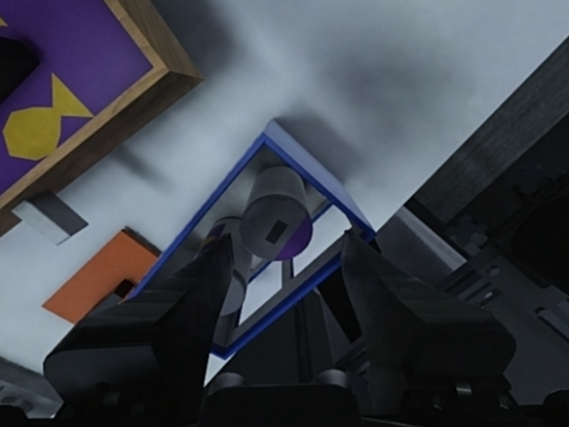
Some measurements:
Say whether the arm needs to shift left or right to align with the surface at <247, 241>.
Left

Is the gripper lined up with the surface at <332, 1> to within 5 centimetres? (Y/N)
N

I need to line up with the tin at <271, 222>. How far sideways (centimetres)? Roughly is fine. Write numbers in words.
Left by one centimetre

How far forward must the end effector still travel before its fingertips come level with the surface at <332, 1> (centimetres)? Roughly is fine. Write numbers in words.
Nine centimetres

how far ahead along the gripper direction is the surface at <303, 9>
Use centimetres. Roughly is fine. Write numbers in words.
Nine centimetres

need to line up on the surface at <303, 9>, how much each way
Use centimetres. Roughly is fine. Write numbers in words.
Right by one centimetre, up by thirteen centimetres

